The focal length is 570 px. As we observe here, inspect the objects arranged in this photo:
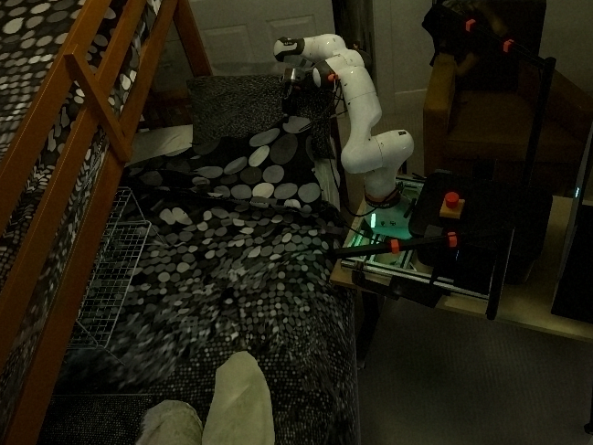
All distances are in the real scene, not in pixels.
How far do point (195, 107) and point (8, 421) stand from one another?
1.815m

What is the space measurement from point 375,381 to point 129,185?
144.1 cm

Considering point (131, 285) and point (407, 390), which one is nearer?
point (131, 285)

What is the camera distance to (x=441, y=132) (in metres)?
2.975

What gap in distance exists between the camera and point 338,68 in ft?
6.454

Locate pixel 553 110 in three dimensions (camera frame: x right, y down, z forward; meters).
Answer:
(1.297, -0.568, 2.884)

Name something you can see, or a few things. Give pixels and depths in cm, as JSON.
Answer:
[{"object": "cream crumpled cloth", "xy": [228, 437], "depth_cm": 172.2}, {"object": "emergency stop button", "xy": [450, 213], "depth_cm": 190.1}]

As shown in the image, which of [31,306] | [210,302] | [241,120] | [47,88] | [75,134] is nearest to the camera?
[31,306]

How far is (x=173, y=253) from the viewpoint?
230.7cm

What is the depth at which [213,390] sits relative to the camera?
1.871m

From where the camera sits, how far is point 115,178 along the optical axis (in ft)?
5.424

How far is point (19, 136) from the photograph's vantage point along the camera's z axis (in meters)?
1.225

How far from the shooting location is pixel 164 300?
2144 millimetres

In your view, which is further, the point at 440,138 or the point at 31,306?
the point at 440,138

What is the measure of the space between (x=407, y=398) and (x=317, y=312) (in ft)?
2.628

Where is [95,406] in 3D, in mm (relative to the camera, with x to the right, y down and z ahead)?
(-659, 602, 1840)

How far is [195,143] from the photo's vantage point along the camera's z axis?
8.391ft

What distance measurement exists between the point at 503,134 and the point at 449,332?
3.418 ft
